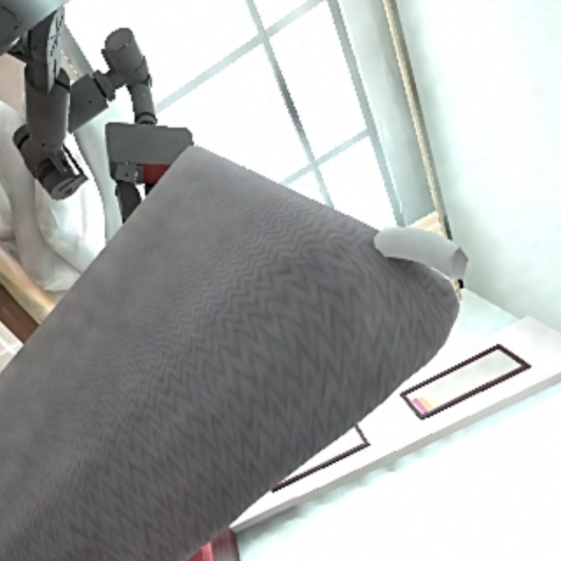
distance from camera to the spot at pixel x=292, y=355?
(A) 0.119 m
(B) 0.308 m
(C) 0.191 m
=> A
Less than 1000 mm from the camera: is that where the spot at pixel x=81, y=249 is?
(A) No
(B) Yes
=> A
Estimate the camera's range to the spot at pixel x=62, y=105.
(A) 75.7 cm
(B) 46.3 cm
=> A
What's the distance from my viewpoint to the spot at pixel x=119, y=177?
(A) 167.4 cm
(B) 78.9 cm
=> B
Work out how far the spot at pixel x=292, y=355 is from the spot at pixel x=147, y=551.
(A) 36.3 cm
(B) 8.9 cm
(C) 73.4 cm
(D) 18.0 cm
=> B
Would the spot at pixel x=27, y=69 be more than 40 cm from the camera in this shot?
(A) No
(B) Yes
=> B
